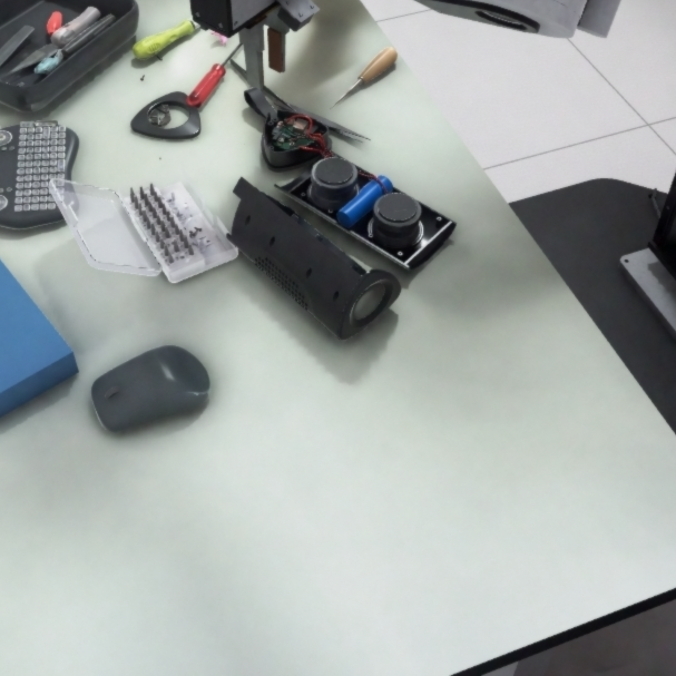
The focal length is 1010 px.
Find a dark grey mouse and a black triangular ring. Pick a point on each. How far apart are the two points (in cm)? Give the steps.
Dark grey mouse: at (140, 399), depth ≈ 79.3 cm
Black triangular ring: at (138, 121), depth ≈ 105.5 cm
Offset in the image plane ≈ 25.1 cm
Depth offset = 105.5 − 79.3 = 26.2 cm
Distance = √(offset in the image plane² + depth offset²) = √(25.1² + 26.2²) = 36.3 cm
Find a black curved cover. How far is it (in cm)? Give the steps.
Pixel: (281, 245)
Opposite edges: (233, 220), (380, 316)
Apparent span = √((380 − 233)² + (316 − 220)²) = 176 px
True span ≈ 15.7 cm
Distance from the camera = focal length × true span / apparent span = 1010 × 15.7 / 176 = 90.1 cm
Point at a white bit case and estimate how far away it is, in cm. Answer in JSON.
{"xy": [136, 216], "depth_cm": 94.8}
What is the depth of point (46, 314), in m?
0.88
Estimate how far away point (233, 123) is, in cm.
106.4
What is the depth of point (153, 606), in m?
0.70
